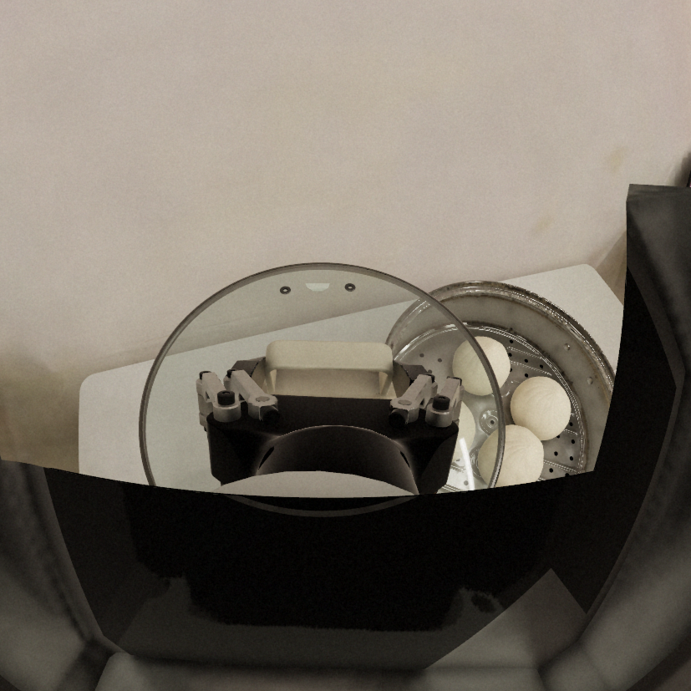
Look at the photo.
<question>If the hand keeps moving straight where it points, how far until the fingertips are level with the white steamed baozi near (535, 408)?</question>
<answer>~9.4 cm</answer>
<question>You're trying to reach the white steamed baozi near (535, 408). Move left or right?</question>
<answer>right</answer>
